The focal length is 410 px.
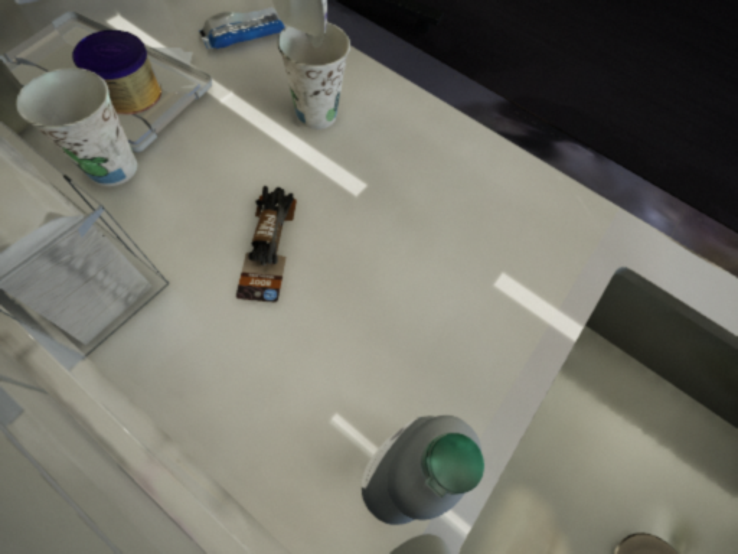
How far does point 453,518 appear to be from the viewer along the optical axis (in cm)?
40.0

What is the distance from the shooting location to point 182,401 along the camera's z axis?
425 millimetres

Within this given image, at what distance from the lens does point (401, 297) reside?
497 mm

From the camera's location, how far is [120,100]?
0.55m

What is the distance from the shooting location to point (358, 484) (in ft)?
1.33

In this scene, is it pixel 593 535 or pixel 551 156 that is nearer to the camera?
pixel 593 535

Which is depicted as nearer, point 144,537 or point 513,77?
point 144,537

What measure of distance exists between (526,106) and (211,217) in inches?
71.56

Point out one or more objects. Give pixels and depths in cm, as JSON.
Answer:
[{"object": "snack bar", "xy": [235, 26], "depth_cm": 65.7}, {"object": "clear napkin holder", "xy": [68, 306], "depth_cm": 37.7}, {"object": "paper cup", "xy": [317, 108], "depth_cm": 56.3}]

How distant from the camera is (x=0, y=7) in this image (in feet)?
2.15

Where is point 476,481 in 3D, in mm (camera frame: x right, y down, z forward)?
(54, 102, 208)

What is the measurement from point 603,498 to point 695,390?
0.23 metres

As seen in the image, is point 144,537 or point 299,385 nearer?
point 144,537

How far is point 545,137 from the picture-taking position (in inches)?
72.41

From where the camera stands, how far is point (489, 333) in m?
0.49

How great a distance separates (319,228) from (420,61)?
1783 millimetres

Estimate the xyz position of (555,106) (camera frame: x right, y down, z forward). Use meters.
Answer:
(0.870, -0.796, 1.930)

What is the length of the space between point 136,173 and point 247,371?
0.31 m
